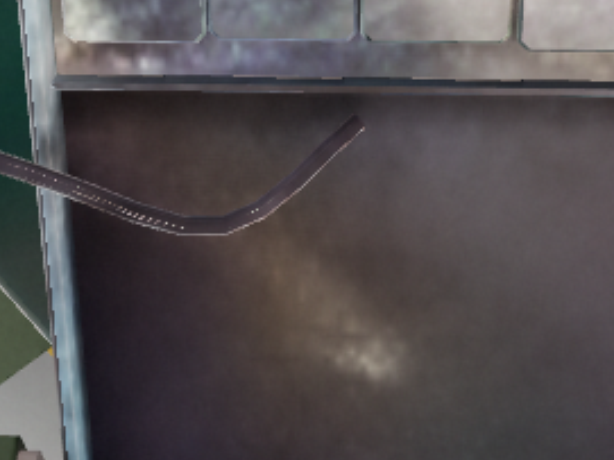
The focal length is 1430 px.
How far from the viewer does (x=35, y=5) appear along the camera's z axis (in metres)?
0.128

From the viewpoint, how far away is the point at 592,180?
0.137 meters

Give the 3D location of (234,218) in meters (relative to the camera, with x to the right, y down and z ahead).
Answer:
(-0.006, -0.001, 0.128)

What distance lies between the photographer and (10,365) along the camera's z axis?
0.950 metres

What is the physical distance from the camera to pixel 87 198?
12.1cm

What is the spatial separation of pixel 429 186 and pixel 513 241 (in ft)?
0.034

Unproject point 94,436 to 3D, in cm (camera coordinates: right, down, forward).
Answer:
(-2.3, 2.2, 15.4)

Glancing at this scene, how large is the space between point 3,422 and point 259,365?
1.329 m

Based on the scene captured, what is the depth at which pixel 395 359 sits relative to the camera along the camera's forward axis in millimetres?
148

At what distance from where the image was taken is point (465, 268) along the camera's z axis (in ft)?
0.468

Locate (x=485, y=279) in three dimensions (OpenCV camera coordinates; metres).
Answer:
(0.018, 0.005, 0.143)

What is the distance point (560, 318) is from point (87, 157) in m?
0.050

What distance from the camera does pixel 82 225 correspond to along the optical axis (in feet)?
0.467

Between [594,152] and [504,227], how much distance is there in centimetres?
1.2

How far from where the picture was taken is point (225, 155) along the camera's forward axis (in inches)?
5.44

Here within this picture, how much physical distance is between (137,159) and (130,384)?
26 millimetres

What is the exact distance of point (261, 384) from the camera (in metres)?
0.150
